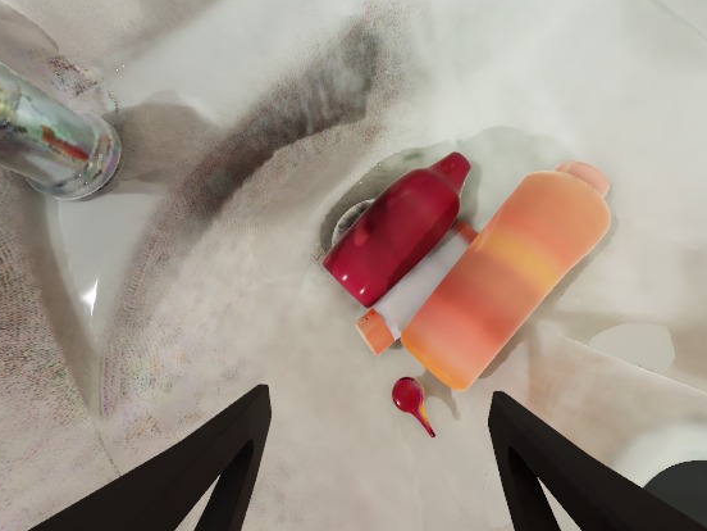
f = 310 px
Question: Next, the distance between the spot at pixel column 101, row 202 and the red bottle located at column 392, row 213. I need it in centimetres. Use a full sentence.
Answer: The 3D distance between the spot at pixel column 101, row 202 and the red bottle located at column 392, row 213 comes to 21.3 cm.

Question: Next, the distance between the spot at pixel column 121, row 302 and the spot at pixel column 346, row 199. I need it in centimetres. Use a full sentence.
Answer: The 3D distance between the spot at pixel column 121, row 302 and the spot at pixel column 346, row 199 comes to 24.5 cm.

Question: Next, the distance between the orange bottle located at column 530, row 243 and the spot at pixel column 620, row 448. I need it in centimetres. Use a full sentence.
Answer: The 3D distance between the orange bottle located at column 530, row 243 and the spot at pixel column 620, row 448 comes to 13.7 cm.

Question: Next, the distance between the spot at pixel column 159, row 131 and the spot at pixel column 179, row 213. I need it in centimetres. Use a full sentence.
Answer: The 3D distance between the spot at pixel column 159, row 131 and the spot at pixel column 179, row 213 comes to 4.9 cm.

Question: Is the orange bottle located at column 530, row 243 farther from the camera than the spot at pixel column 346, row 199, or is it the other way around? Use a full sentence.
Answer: As for the orange bottle located at column 530, row 243 and the spot at pixel column 346, row 199, the farther away is the spot at pixel column 346, row 199.

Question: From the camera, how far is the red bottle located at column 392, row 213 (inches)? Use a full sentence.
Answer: The depth of the red bottle located at column 392, row 213 is 11.7 in.

